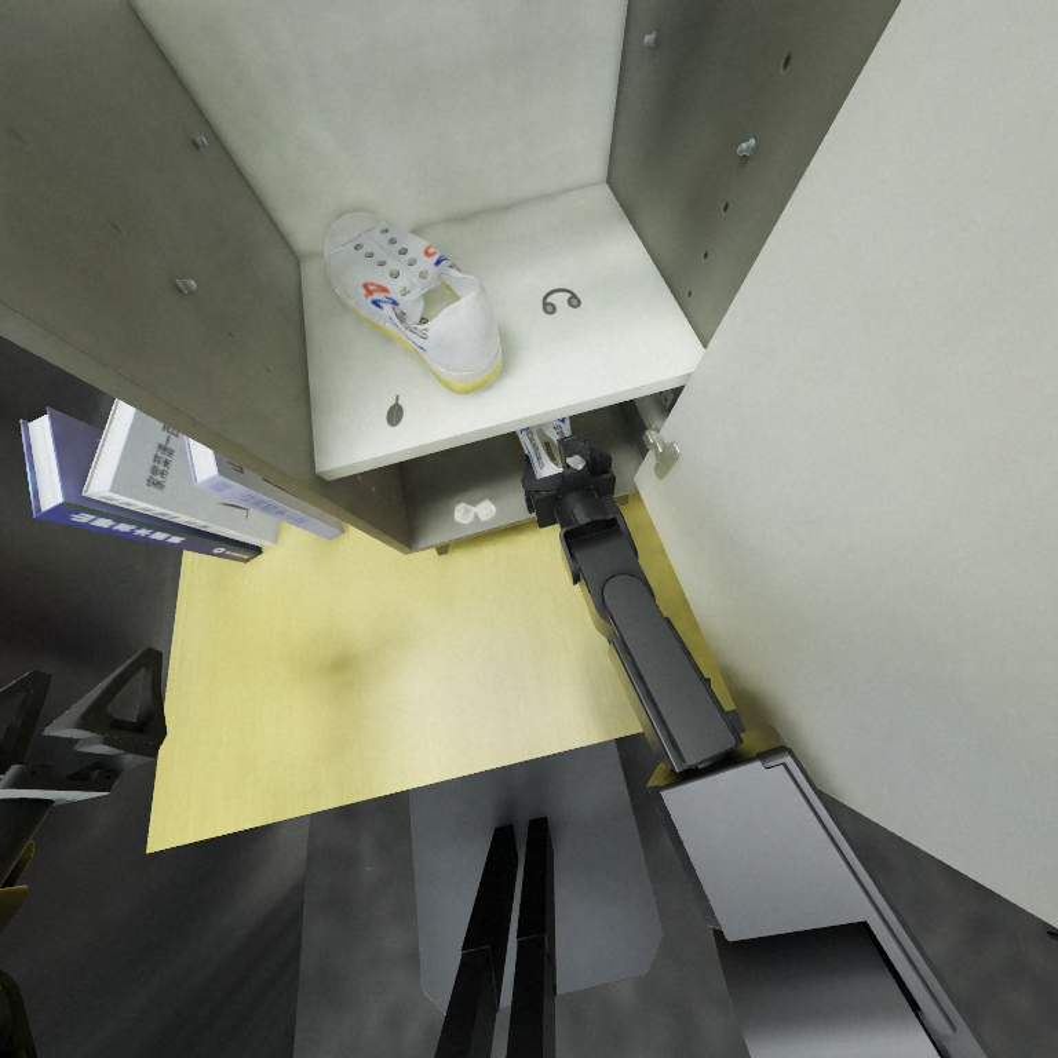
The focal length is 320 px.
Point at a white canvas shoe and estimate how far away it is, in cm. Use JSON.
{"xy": [389, 263], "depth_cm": 29.4}
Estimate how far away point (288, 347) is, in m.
0.29
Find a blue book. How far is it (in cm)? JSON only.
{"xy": [51, 481], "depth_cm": 38.3}
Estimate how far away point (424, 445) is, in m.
0.28
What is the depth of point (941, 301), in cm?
12.6
